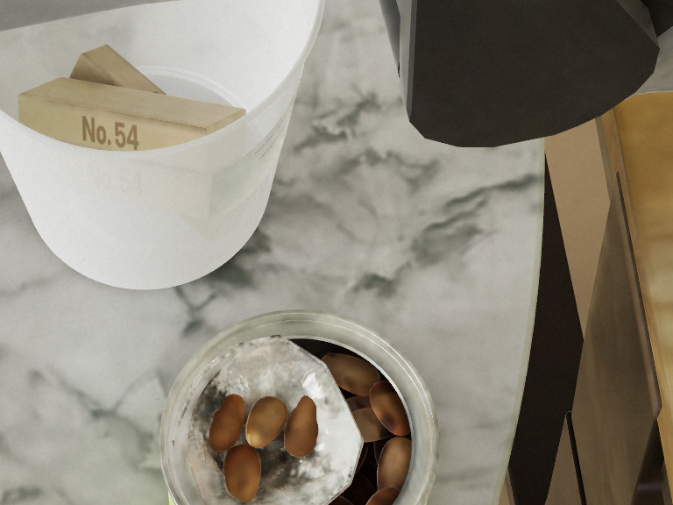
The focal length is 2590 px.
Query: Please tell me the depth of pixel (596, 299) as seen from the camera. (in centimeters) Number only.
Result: 104.1
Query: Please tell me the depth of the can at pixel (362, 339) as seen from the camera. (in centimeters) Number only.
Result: 81.2
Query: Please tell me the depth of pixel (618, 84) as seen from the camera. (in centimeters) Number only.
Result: 63.6
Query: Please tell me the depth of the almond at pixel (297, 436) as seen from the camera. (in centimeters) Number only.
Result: 80.7
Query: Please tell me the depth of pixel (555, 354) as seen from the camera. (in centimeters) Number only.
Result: 149.6
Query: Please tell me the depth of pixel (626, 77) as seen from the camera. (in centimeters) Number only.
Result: 63.3
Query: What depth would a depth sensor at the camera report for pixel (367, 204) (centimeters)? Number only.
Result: 89.3
